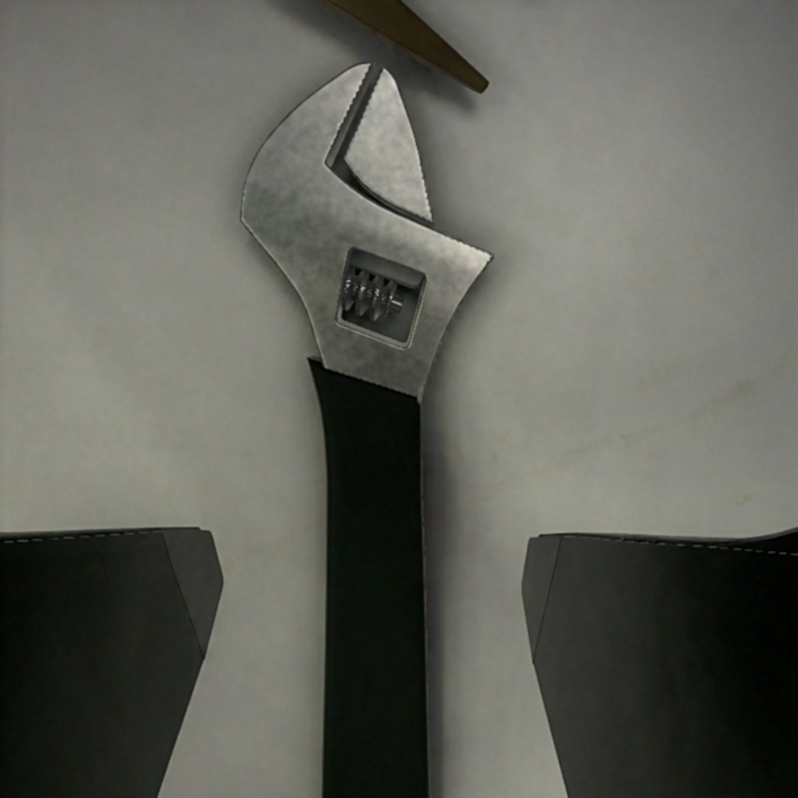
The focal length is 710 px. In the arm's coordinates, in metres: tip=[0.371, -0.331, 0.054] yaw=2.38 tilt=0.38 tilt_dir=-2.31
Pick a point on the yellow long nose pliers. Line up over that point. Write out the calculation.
Yellow long nose pliers: pixel (444, 58)
Where the gripper would land: (375, 457)
Gap right in the picture ≈ 0.014 m
Gap up in the picture ≈ 0.078 m
Picture right, in the arm's axes = (cos(yaw), sin(yaw)) = (cos(2.38), sin(2.38)) = (-0.724, 0.690)
Picture up, in the arm's axes = (-sin(yaw), cos(yaw)) = (-0.690, -0.724)
Move = gap right × picture right + gap up × picture up = 0.014 × (-0.724, 0.690) + 0.078 × (-0.690, -0.724) = (-0.064, -0.047) m
Target = tip + move = (0.371, -0.331) + (-0.064, -0.047) = (0.307, -0.378) m
Length of the move = √((-0.064)² + (-0.047)²) = 0.079 m
Already lined up (within 0.02 m)? 0.079 ≥ 0.02, so no
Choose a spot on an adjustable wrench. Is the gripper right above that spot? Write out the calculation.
Adjustable wrench: pixel (381, 472)
Where the gripper would land: (375, 457)
Gap right in the picture ≈ 0.001 m
Gap up in the picture ≈ -0.003 m
Picture right, in the arm's axes = (cos(yaw), sin(yaw)) = (cos(2.38), sin(2.38)) = (-0.724, 0.690)
Picture up, in the arm's axes = (-sin(yaw), cos(yaw)) = (-0.690, -0.724)
Move = gap right × picture right + gap up × picture up = 0.001 × (-0.724, 0.690) + (-0.003) × (-0.690, -0.724) = (0.001, 0.003) m
Target = tip + move = (0.371, -0.331) + (0.001, 0.003) = (0.372, -0.328) m
Length of the move = √(0.001² + 0.003²) = 0.003 m
Lined up (within 0.02 m)? 0.003 < 0.02, so yes
